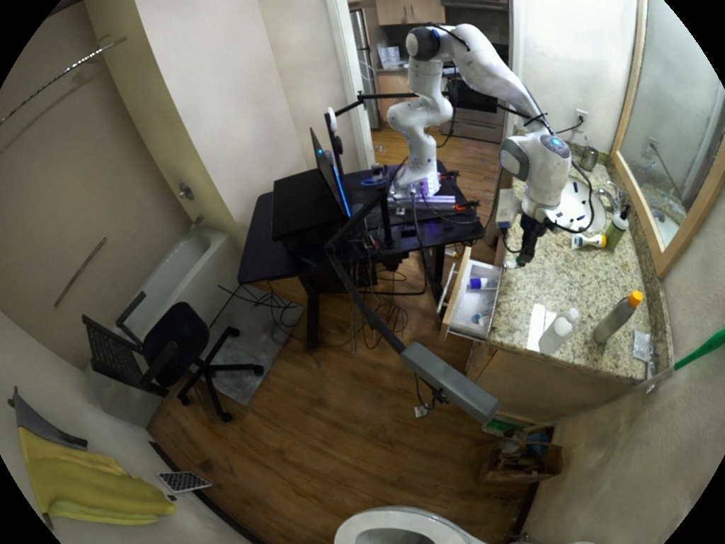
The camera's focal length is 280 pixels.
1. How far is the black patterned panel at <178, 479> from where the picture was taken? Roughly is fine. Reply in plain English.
About 0.99 m from the camera.
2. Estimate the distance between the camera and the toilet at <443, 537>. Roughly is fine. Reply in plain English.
Approximately 0.60 m.
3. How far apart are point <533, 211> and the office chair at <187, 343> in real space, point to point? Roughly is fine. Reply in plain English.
The distance is about 1.49 m.
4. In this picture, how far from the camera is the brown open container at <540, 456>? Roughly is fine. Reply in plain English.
Close to 0.83 m.
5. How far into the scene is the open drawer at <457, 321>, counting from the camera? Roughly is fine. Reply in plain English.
The depth is 0.76 m.
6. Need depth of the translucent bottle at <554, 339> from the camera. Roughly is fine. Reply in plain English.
It's roughly 0.52 m from the lens.
